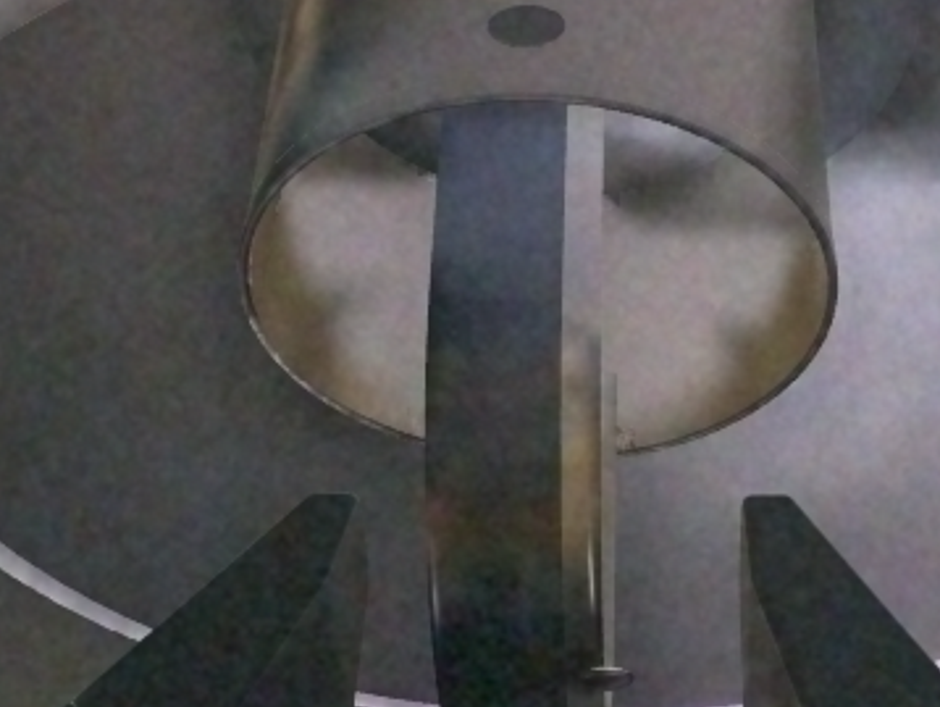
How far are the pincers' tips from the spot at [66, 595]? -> 5 centimetres
